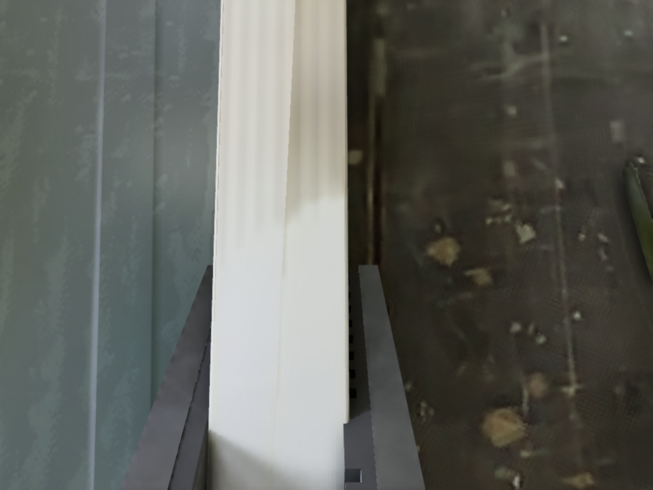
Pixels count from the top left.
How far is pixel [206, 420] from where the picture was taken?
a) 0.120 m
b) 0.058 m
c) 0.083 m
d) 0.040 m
c)
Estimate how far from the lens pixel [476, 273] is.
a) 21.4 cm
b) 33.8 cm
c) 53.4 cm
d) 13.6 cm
a)
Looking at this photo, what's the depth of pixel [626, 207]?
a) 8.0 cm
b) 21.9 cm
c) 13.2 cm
b)
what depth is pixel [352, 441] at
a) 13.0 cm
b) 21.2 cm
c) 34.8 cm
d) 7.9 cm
d)
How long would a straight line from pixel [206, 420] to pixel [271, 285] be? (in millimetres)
20 mm
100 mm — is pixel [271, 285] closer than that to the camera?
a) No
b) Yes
b)
